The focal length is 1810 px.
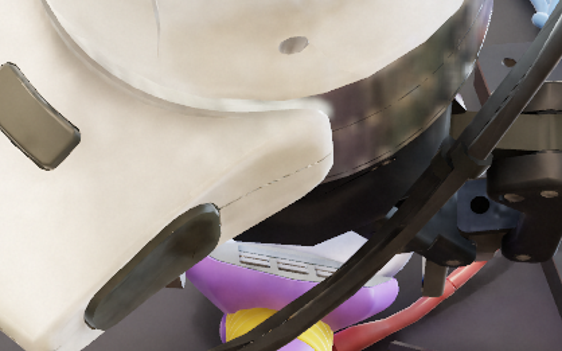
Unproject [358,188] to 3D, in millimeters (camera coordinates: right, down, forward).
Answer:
(16, 3, 380)

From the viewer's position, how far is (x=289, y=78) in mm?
303

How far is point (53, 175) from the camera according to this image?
0.324 m

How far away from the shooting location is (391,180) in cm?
38.6

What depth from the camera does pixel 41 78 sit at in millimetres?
327

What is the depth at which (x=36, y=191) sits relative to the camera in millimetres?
324

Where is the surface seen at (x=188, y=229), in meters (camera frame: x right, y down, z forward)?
(-0.017, 0.010, 0.325)

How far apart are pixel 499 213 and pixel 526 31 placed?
0.294 metres

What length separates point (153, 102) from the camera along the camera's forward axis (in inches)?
12.53

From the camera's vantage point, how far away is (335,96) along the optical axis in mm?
315

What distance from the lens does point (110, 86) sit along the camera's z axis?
1.059ft

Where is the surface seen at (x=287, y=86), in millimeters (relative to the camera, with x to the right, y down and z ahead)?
(1, -15, 305)

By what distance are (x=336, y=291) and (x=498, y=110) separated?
0.198ft

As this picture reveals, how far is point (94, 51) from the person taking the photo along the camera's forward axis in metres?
0.317
